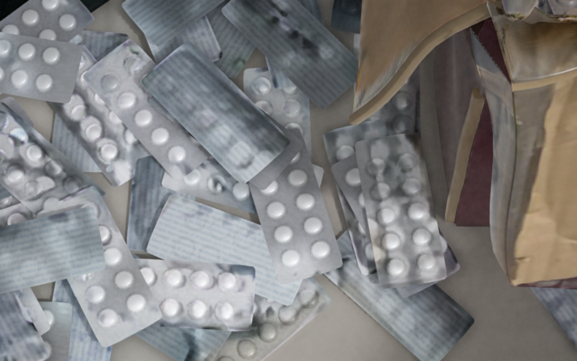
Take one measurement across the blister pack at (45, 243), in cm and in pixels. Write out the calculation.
Actual size ≈ 3.4 cm
Edge pixels: (39, 217), (54, 281)
Size in pixels = sqrt((54 - 39)^2 + (281 - 217)^2) = 66 px
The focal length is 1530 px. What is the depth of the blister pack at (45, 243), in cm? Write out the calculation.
Distance = focal length * actual size / size in pixels = 1530 * 3.4 / 66 = 78.8 cm
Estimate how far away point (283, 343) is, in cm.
77.2
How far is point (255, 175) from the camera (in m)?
0.780
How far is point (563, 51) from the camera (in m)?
0.495
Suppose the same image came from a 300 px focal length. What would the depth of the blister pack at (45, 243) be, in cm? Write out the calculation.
Distance = focal length * actual size / size in pixels = 300 * 3.4 / 66 = 15.5 cm
